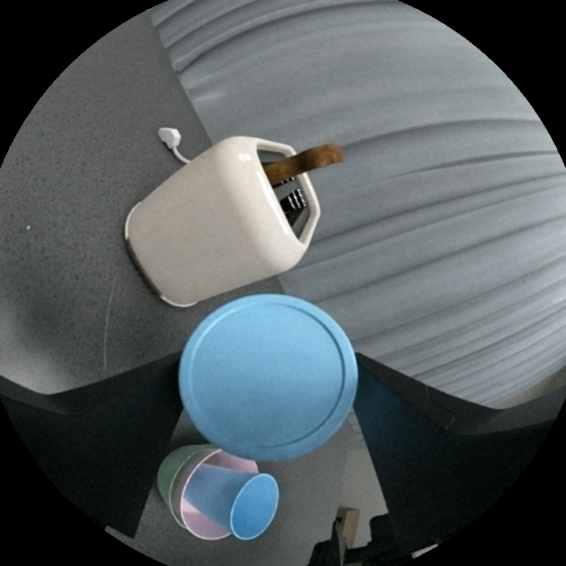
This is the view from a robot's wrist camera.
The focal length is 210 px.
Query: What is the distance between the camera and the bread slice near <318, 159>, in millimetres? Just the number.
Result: 144
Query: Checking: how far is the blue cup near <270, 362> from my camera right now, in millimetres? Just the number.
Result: 59
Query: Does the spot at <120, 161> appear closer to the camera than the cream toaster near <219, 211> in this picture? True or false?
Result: False
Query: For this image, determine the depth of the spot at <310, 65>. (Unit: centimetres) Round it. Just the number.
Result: 25
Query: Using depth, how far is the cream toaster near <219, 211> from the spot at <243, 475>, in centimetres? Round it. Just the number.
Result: 22
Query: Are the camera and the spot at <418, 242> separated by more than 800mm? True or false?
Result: False
